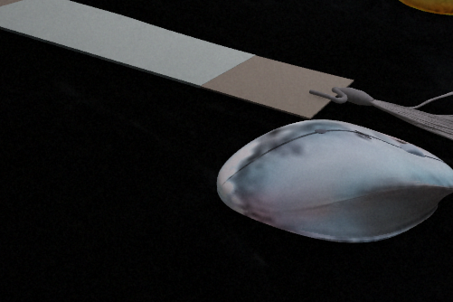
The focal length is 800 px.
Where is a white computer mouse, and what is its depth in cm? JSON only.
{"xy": [380, 175], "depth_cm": 31.3}
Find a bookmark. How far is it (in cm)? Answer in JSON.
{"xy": [252, 70], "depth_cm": 45.2}
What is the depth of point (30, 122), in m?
0.344
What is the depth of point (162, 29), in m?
0.486
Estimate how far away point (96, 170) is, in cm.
31.8
